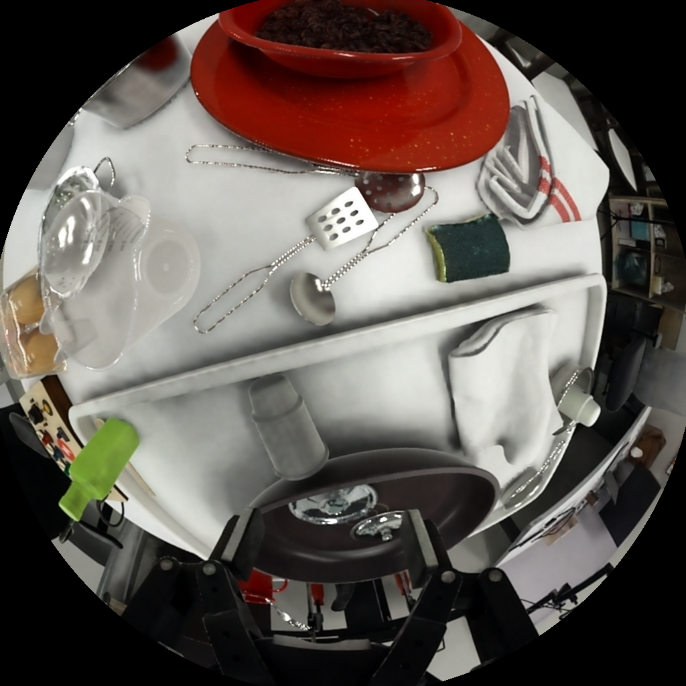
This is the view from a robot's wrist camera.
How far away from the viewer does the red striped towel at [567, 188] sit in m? 0.107
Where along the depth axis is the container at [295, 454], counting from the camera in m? 0.149
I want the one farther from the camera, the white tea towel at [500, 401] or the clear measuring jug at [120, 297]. white tea towel
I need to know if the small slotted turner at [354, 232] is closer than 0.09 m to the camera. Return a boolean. False
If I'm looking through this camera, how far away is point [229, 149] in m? 0.116
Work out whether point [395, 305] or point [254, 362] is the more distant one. point [395, 305]
